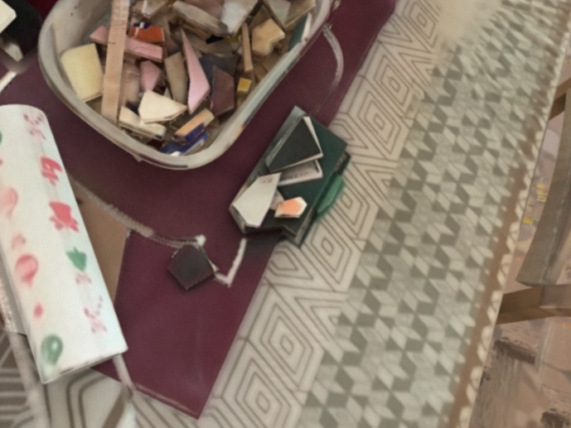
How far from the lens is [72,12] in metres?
0.477

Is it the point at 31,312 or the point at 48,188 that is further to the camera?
the point at 48,188

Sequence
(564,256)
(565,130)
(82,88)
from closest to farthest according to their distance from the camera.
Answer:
(82,88) < (564,256) < (565,130)

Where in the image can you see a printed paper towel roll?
(60, 325)

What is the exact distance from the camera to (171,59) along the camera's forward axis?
0.508 m

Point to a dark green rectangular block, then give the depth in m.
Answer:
(292,184), 0.528 m

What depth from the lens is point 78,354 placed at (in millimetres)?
383

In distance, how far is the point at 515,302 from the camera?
0.722m

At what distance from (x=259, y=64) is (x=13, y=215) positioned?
283 mm

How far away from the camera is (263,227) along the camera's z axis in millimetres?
507

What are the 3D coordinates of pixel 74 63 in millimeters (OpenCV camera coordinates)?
(-191, -136, 474)

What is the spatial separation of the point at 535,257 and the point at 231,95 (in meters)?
0.490

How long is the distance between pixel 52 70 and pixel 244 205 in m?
0.203

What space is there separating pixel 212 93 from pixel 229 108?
0.022 metres

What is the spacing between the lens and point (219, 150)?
465 millimetres

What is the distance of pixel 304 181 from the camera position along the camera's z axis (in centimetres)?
53.2

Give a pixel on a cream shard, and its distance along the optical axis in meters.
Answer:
(161, 109), 0.479 meters

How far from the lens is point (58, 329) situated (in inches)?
15.17

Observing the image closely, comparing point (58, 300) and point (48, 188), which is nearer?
point (58, 300)

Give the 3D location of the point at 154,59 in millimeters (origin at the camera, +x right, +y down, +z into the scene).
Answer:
(-125, -147, 498)
